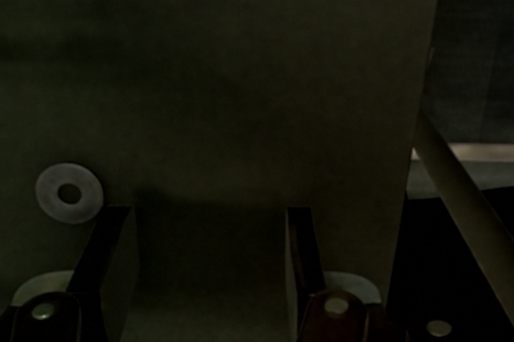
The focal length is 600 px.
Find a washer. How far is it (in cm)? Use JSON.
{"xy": [66, 171], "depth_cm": 16.7}
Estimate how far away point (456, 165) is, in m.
0.676
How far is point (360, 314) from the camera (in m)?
0.114
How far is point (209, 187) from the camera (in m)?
0.171
